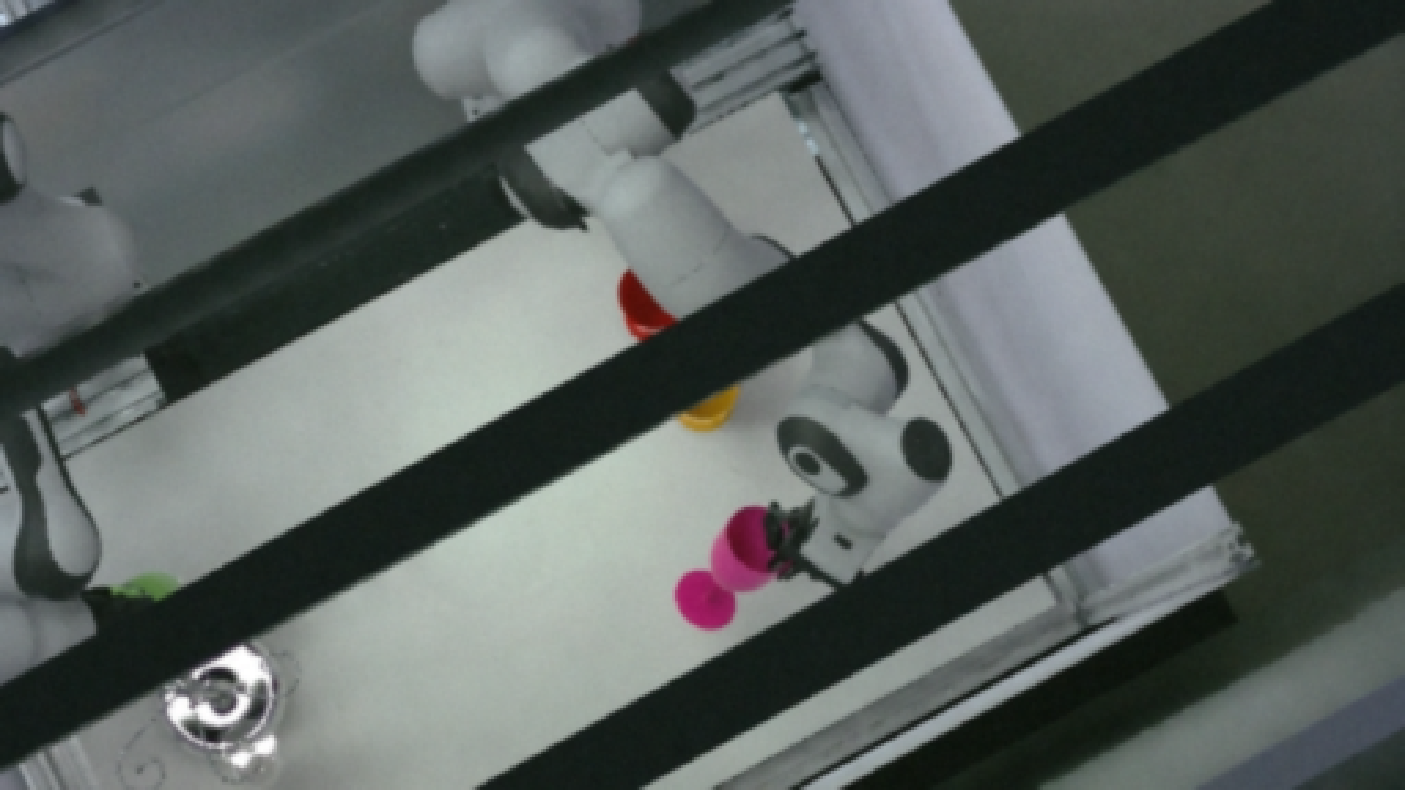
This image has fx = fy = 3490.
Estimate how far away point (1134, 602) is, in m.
3.752
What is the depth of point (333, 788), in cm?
412.3
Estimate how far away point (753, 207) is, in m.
4.206
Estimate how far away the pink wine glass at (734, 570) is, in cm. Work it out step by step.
Actual size ≈ 6.9 cm
Opposite edges: (710, 547), (754, 590)
Apparent size = √((754 - 710)² + (590 - 547)²) = 62 px
Distance from the camera = focal length × actual size / apparent size = 3490 × 6.9 / 62 = 388.4 cm
